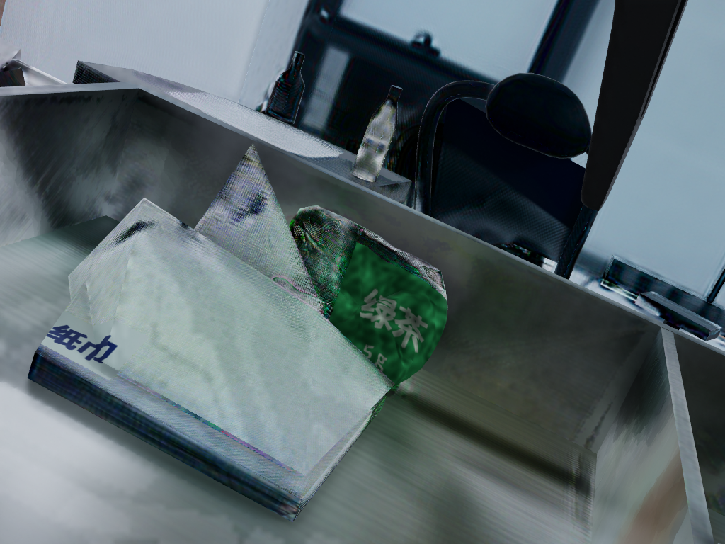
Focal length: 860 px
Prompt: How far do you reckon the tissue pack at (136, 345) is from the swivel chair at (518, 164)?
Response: Approximately 1.80 meters.

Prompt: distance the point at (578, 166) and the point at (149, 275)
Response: That's roughly 1.80 meters.

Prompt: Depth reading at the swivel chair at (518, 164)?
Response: 2.06 meters from the camera.

